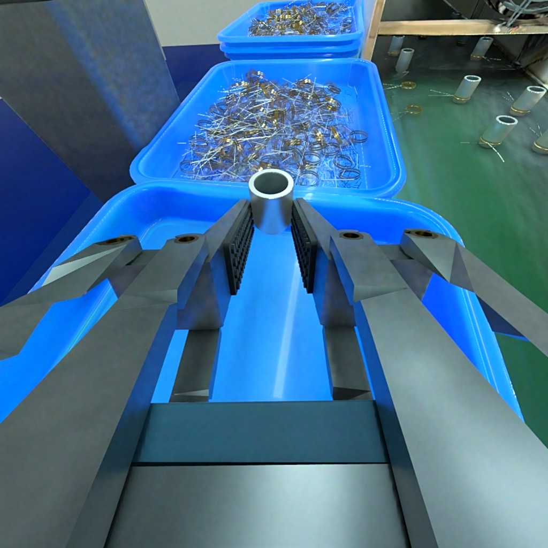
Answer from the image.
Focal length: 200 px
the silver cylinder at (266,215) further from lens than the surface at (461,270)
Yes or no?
yes
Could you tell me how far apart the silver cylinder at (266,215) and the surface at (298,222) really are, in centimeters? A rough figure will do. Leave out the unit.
3
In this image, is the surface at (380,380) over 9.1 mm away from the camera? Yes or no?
yes
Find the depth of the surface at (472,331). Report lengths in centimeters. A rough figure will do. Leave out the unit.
12
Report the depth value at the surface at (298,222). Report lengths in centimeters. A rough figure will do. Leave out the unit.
9
